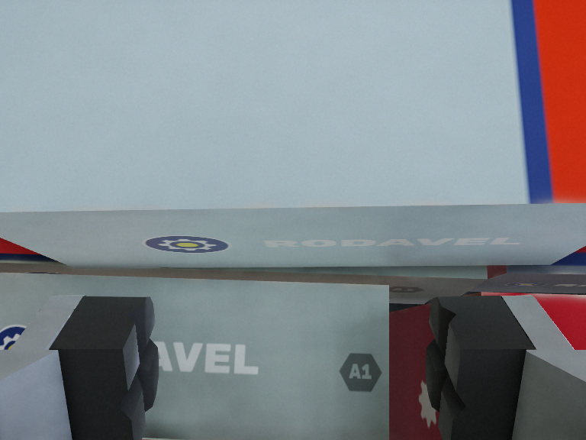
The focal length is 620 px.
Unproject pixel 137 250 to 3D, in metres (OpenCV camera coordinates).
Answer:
(-0.035, 0.007, 0.142)

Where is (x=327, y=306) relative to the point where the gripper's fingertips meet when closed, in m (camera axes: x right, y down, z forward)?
(0.009, 0.004, 0.058)

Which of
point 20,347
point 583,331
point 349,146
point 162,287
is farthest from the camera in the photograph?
point 162,287

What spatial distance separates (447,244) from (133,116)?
0.070 meters

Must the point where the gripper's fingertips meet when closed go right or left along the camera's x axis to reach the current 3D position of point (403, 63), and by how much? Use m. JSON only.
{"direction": "right", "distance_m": 0.020}

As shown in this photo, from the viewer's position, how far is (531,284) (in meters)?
0.189

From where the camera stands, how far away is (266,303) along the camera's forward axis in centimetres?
15.9

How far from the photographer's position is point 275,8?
0.377 feet

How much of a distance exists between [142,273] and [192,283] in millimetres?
20

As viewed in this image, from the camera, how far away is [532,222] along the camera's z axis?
0.377 feet

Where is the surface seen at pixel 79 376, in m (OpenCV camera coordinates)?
(-0.028, 0.020, 0.081)

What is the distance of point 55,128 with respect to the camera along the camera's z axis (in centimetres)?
11.2

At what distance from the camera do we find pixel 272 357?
0.511 feet

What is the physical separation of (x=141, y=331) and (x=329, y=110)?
0.049 m

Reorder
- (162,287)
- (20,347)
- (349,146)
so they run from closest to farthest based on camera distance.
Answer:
(20,347), (349,146), (162,287)

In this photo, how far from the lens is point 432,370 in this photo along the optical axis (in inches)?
3.76

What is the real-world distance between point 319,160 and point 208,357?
2.80 inches

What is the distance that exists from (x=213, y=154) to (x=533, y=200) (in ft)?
0.178

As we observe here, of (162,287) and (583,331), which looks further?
(162,287)

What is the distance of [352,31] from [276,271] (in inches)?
2.78

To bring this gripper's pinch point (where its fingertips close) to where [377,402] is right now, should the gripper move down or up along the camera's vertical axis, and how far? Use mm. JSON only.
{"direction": "down", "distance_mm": 27}

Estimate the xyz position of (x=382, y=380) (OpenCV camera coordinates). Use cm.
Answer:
(2.2, 4.0, 15.4)

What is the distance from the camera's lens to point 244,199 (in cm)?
10.6

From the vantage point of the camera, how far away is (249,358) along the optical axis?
15.6cm

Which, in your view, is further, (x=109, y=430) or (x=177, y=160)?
(x=177, y=160)

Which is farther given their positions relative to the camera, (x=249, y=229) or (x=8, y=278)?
(x=8, y=278)

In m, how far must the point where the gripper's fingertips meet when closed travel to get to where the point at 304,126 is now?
0.035
